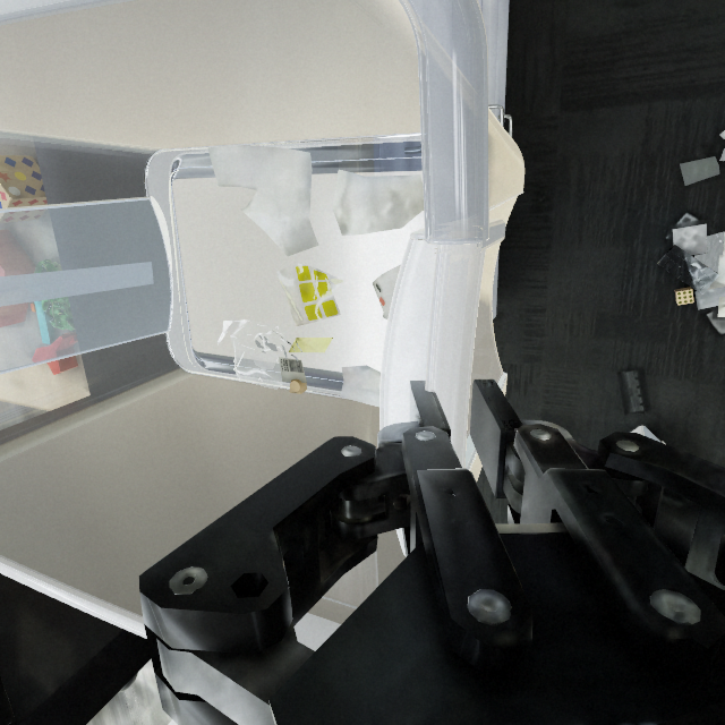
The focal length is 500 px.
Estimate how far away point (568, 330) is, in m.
1.264
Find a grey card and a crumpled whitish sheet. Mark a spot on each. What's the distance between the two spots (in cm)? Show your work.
Grey card: pixel (711, 167), depth ≈ 104.4 cm
Crumpled whitish sheet: pixel (401, 205), depth ≈ 41.2 cm
Difference across the image ≈ 74.7 cm
Depth difference = 104.4 - 41.2 = 63.2 cm
Total distance = √(difference across the image² + depth difference²) = √(74.7² + 63.2²) = 97.8 cm
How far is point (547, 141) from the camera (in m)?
1.160
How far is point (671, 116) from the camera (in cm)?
105.0
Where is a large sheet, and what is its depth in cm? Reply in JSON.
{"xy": [256, 169], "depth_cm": 45.9}
